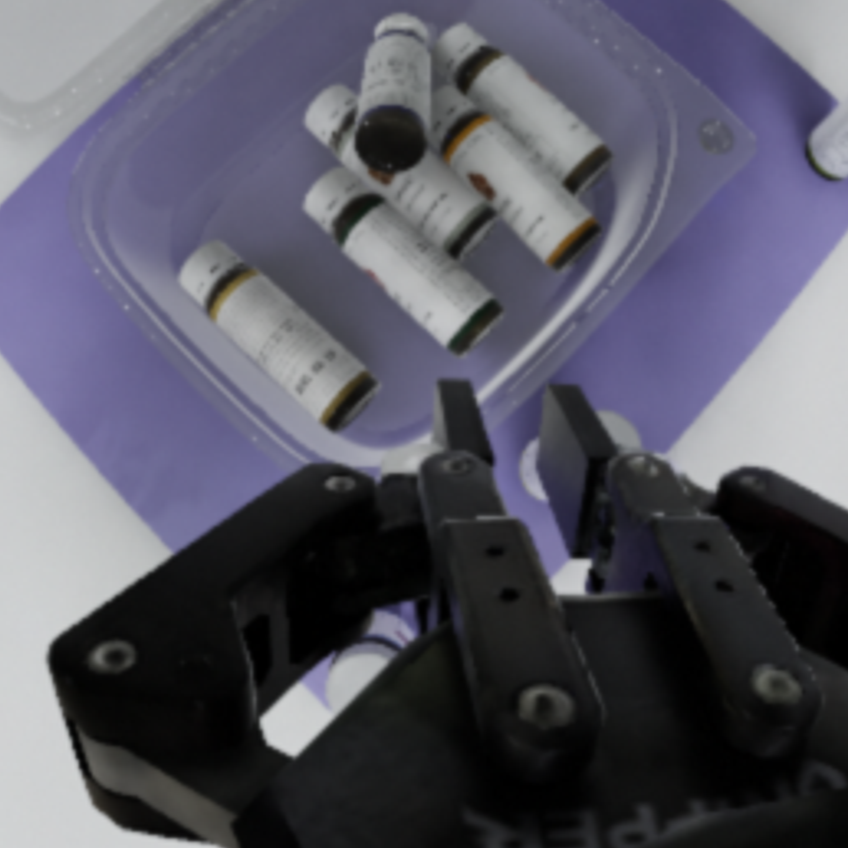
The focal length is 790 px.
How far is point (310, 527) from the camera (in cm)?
10.7
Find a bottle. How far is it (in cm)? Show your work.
Pixel: (566, 218)
Edges: (453, 124), (584, 256)
Size in pixels = √((584 − 453)² + (256 − 124)²) = 186 px
Actual size ≈ 6.6 cm
Depth = focal length × actual size / size in pixels = 790 × 6.6 / 186 = 28.0 cm
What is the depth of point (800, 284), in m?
0.281
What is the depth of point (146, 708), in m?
0.075
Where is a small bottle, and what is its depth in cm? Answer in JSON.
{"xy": [497, 87], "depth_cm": 26.8}
